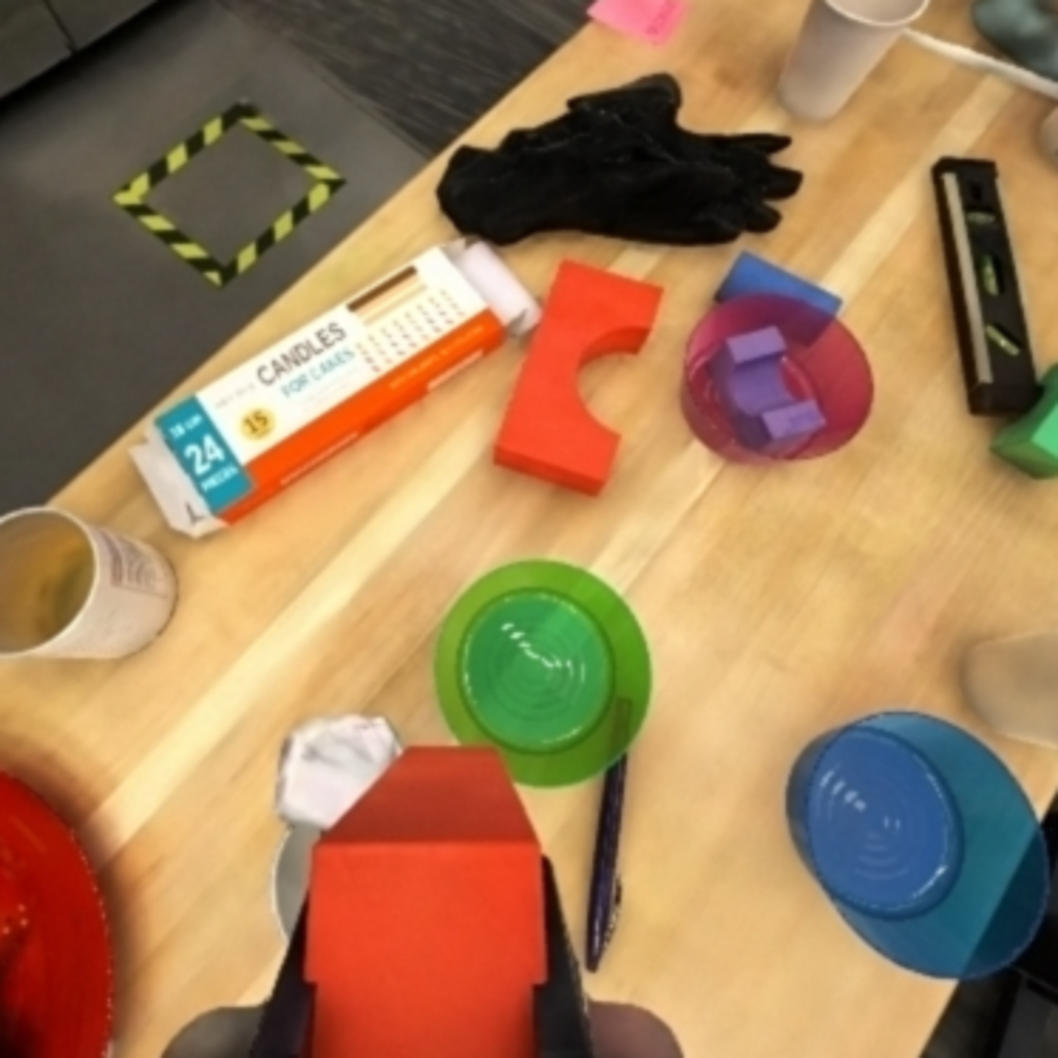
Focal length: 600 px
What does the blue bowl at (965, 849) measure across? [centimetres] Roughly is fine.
12 centimetres, roughly.

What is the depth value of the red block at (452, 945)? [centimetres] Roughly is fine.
About 9 centimetres from the camera.

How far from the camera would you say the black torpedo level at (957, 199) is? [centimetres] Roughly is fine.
47 centimetres or so.

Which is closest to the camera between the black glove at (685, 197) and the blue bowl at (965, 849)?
The blue bowl.

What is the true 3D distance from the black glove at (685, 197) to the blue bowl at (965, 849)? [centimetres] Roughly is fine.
Looks like 43 centimetres.

